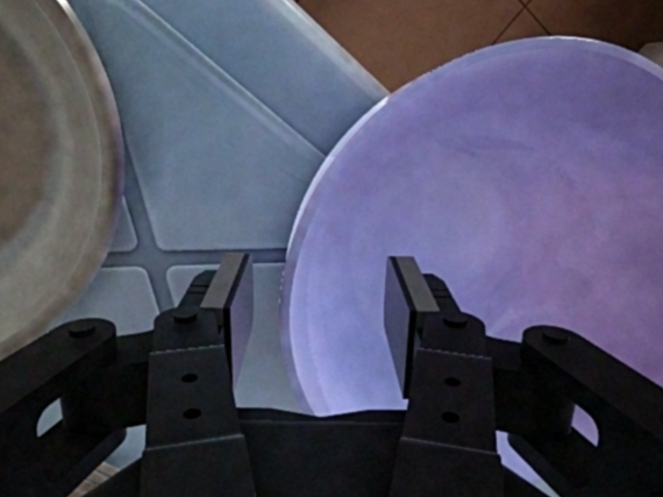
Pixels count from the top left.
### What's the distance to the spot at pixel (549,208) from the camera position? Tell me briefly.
Approximately 9.2 inches.

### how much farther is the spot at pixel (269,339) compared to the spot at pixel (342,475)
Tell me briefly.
6.3 inches more distance.

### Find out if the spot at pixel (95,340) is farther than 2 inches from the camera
yes

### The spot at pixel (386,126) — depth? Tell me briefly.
The camera is 7.7 inches from the spot at pixel (386,126).

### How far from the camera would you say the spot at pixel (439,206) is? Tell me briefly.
Roughly 8.9 inches from the viewpoint.

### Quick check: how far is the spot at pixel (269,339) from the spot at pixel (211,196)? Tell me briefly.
Best guess: 2.5 inches.

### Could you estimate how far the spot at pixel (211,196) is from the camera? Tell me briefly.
Depth: 8.3 inches.

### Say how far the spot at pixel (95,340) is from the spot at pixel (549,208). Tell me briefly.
About 7.3 inches apart.

